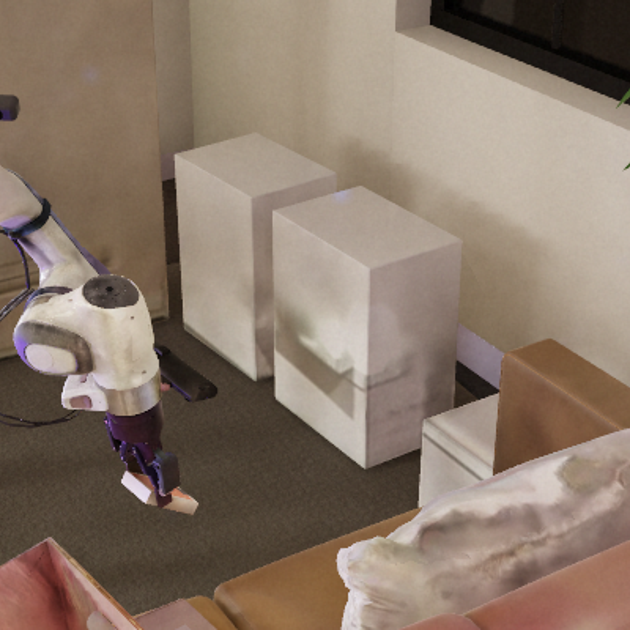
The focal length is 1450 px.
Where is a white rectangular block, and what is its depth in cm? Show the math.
Position in the image: (397, 364)
Edges: (367, 189), (367, 467)
Apparent size = 467 - 189 = 278 px
Real size: about 66.0 cm
Distance = focal length * real size / apparent size = 1450 * 66.0 / 278 = 344.2 cm
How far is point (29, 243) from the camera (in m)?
1.887
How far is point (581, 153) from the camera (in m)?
3.163
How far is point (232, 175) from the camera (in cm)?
358.7
